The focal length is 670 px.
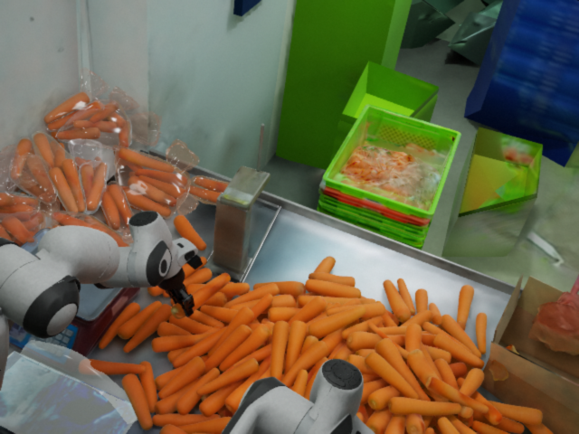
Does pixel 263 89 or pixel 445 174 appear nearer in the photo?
pixel 445 174

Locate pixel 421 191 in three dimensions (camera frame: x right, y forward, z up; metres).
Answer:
(0.485, 2.483, 0.095)

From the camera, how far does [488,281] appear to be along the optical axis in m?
2.267

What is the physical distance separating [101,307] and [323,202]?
0.942 m

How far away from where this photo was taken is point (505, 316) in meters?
1.827

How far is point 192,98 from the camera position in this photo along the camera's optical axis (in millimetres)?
2751

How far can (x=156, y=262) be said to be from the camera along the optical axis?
1528 millimetres

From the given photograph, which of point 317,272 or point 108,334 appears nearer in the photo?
point 108,334

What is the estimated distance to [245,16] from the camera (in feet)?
9.650

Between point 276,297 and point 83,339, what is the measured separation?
55.3cm

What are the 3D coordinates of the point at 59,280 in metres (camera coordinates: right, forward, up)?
(-0.400, 1.171, -0.111)

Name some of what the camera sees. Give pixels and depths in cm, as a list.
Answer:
- orange carrot (197, 296): 181.4 cm
- grey metal column (237, 196): 197.7 cm

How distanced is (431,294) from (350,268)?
0.276m

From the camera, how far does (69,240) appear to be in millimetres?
1215

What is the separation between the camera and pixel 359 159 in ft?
8.423

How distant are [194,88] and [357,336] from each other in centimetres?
138.5

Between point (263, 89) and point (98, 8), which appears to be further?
point (263, 89)

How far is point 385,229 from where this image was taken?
2.441 metres
